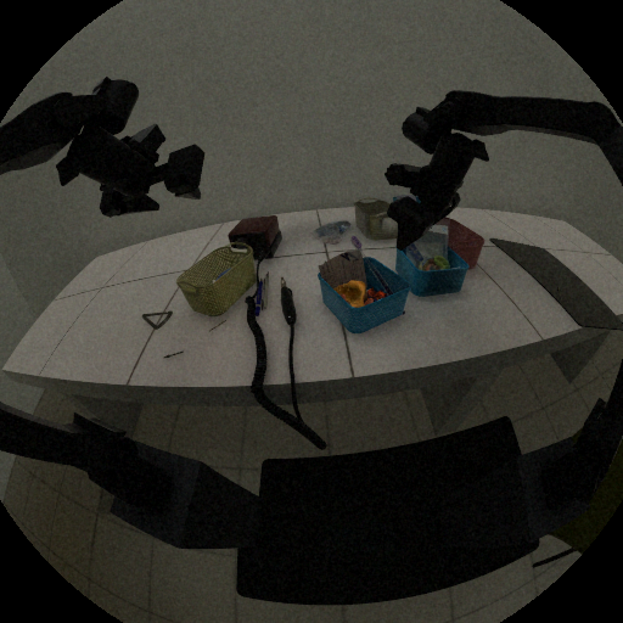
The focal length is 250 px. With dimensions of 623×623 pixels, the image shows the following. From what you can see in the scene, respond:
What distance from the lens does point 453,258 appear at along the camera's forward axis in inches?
21.78

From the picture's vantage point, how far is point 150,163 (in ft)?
0.786

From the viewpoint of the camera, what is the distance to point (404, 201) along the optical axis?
0.313 meters

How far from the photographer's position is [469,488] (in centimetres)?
34.0

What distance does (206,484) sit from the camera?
0.291 meters

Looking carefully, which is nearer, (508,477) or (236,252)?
(508,477)

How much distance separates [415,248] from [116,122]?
63.3cm

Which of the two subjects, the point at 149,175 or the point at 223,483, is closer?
the point at 149,175

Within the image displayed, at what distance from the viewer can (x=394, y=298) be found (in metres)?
0.443

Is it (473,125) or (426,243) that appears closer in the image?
(473,125)

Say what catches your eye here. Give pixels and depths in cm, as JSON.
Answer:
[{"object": "blue basket", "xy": [349, 319], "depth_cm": 44.1}, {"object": "green basket", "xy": [240, 279], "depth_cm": 56.5}, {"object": "dark mat", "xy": [578, 295], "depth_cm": 46.4}, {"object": "black coiled cord", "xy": [261, 371], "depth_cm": 39.5}]

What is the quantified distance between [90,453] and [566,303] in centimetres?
99.9

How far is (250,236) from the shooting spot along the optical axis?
0.691 meters

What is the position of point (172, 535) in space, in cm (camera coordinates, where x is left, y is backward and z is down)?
(18.5, -19.9, 29.8)

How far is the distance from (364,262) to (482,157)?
0.349 metres

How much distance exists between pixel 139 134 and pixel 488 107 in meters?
0.453

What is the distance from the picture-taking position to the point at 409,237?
36.3 cm

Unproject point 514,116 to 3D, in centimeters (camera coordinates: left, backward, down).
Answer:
(-21.6, -14.5, -20.9)
